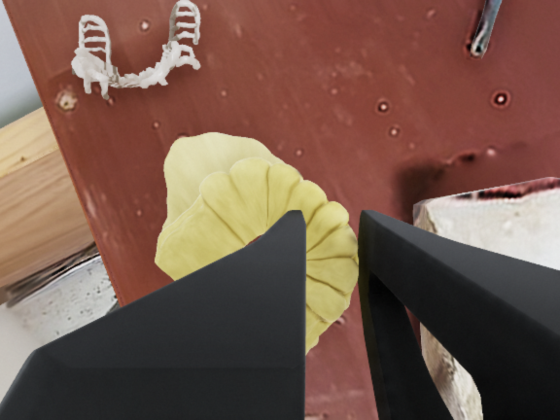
Which is the closer of the two, the spot at (x=379, y=417) or the dental prosthetic at (x=95, y=65)? the spot at (x=379, y=417)
Estimate the camera's range to the spot at (x=211, y=251). 4.5 inches
Please compute the straight-line distance between the spot at (x=347, y=249) and the spot at (x=277, y=178). 0.8 inches
